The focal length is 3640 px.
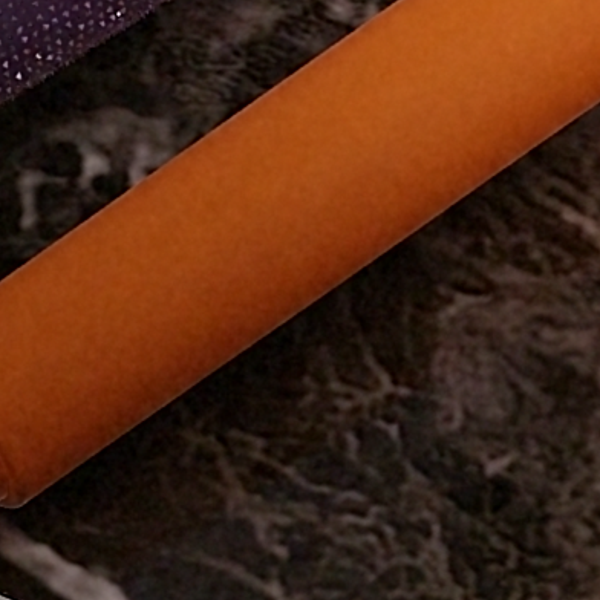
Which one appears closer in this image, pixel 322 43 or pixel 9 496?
pixel 9 496

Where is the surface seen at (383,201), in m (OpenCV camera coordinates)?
(0.013, -0.016, 0.589)

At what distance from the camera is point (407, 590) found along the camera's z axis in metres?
0.572

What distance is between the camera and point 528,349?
1.976 ft

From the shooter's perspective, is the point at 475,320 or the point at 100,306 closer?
the point at 100,306

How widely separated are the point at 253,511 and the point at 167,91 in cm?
9.4

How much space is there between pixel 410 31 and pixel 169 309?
0.214 feet

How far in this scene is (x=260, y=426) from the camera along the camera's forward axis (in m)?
0.593

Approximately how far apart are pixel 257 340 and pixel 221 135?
3.4 cm

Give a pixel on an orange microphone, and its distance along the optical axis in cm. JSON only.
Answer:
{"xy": [294, 228], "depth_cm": 58.1}

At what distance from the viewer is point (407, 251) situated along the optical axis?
2.023 feet

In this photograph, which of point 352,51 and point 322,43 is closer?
point 352,51

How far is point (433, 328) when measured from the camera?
23.85 inches

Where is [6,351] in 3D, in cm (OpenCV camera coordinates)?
(-4.5, 0.8, 56.4)

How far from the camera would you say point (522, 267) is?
614 mm

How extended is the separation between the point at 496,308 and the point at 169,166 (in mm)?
62

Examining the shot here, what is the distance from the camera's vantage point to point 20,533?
58.1 cm

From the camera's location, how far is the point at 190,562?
0.576m
